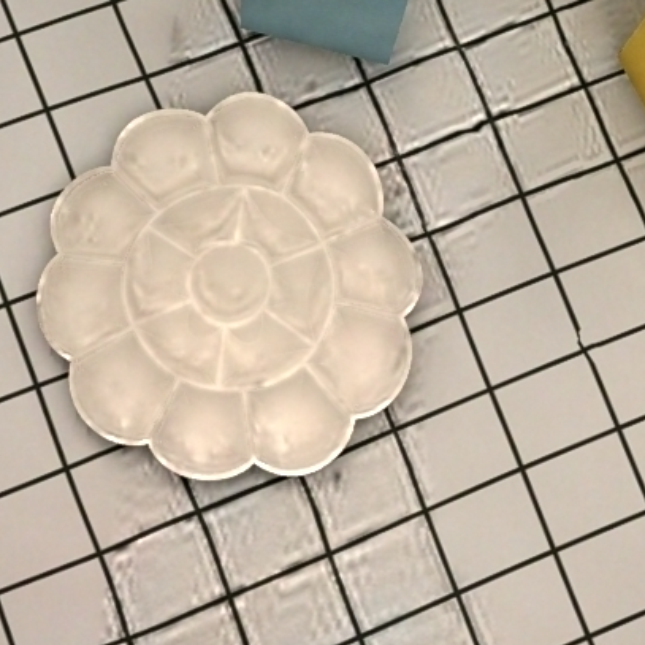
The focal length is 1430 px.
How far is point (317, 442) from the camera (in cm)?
63.5
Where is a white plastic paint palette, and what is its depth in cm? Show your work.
Location: (206, 301)
Edge pixels: (141, 115), (315, 470)
Span in pixels = √((315 - 141)² + (470 - 115)²) = 395 px
Actual span ≈ 17.8 cm
Depth = focal length × actual span / span in pixels = 1430 × 17.8 / 395 = 64.4 cm
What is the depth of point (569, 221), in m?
0.66
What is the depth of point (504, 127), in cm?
66.4
